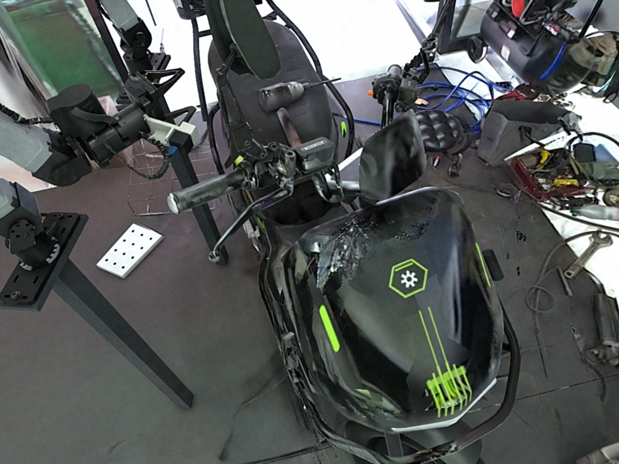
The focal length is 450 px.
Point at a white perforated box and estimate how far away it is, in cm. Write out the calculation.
Position in the image: (135, 237)
Opposite edges: (108, 271), (149, 230)
Size in the image = √((149 − 108)² + (271 − 230)²) = 58 px
Actual size ≈ 24.7 cm
Distance = focal length × actual size ÷ size in the image = 450 × 24.7 ÷ 58 = 191.6 cm
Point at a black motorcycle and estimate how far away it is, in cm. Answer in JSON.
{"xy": [383, 306], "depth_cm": 76.8}
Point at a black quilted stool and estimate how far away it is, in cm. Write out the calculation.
Position in the image: (437, 128)
Opposite edges: (435, 109), (451, 174)
Size in the image = √((451 − 435)² + (174 − 109)²) = 67 px
Actual size ≈ 32.0 cm
Distance = focal length × actual size ÷ size in the image = 450 × 32.0 ÷ 67 = 214.9 cm
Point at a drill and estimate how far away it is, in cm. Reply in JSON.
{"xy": [290, 94], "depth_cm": 123.9}
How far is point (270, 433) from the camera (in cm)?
146.0
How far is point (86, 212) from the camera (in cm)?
218.0
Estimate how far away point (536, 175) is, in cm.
199.9
